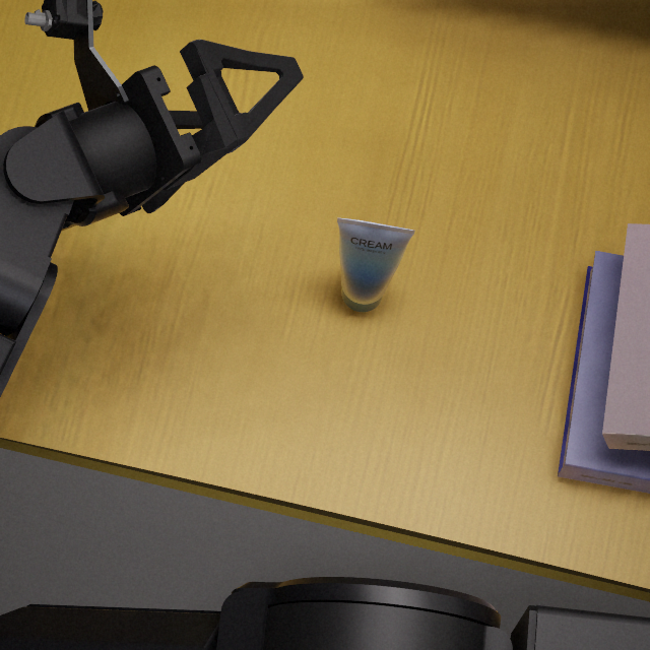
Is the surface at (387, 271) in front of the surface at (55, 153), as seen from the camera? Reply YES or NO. NO.
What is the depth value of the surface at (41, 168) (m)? 1.32 m.
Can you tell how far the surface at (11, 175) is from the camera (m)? 1.31 m.
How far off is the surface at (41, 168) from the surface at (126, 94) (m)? 0.08 m.
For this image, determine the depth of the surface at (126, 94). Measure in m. 1.37 m.
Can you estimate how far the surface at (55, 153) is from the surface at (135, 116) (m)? 0.07 m.
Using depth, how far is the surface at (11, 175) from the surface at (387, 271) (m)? 0.38 m.
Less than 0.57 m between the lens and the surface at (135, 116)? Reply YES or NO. NO.
